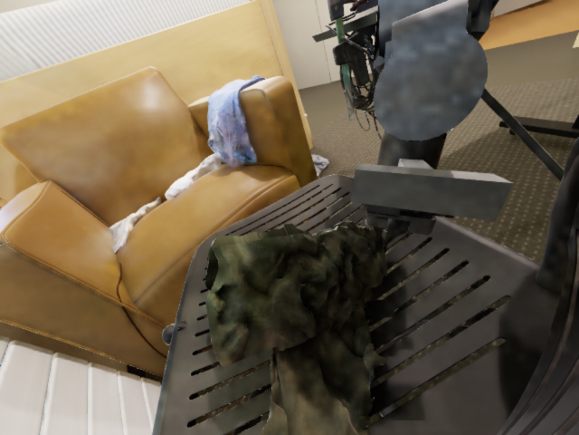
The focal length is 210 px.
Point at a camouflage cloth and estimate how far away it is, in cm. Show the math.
Position in the image: (318, 336)
Edges: (208, 328), (369, 328)
Apparent size = 369 - 208 = 161 px
Physical size ≈ 18.6 cm
Depth = focal length * physical size / apparent size = 210 * 18.6 / 161 = 24.3 cm
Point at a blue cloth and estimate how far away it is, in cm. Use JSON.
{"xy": [223, 114], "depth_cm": 63.1}
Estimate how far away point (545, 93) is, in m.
1.248
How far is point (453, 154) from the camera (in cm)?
113.2
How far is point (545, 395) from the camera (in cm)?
10.2
